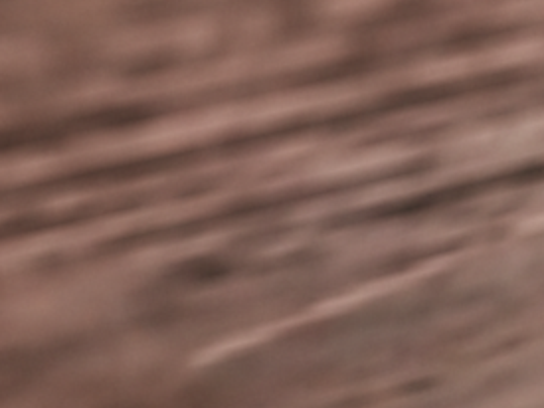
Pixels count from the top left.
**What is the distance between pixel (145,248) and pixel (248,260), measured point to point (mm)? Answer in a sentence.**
The Euclidean distance from pixel (145,248) to pixel (248,260) measures 7 mm.

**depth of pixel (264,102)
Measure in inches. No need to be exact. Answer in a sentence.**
Along the camera's viewing axis, pixel (264,102) is 3 in out.

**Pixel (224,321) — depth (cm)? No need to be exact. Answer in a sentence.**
Measured from the camera, pixel (224,321) is 9 cm away.

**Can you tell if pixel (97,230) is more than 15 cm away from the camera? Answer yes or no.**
no

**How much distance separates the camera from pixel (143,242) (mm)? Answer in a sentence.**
From where the picture was taken, pixel (143,242) is about 78 mm away.

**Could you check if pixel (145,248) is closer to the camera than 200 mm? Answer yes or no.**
yes

